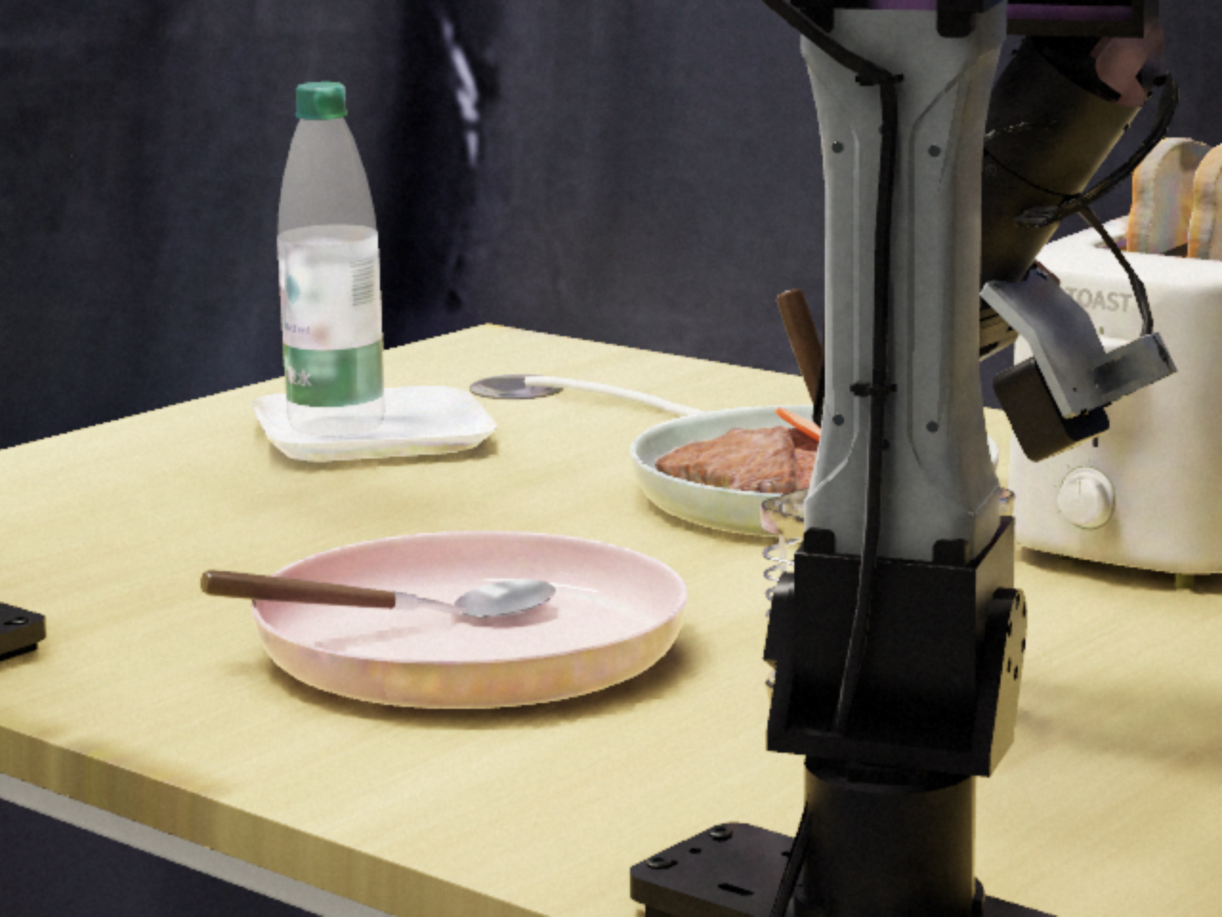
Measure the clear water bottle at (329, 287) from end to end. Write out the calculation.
Actual span: about 19.8 cm
Endpoints: (321, 120), (338, 437)
Apparent span = sqrt((338 - 321)^2 + (437 - 120)^2) = 317 px
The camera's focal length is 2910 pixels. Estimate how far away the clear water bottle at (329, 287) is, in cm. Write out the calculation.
Depth = focal length * actual span / apparent span = 2910 * 19.8 / 317 = 181.8 cm
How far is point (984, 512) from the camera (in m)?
1.031
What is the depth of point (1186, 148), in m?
1.551
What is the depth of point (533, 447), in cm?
180.6
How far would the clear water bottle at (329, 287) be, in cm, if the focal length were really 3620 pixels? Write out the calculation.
Depth = focal length * actual span / apparent span = 3620 * 19.8 / 317 = 226.1 cm
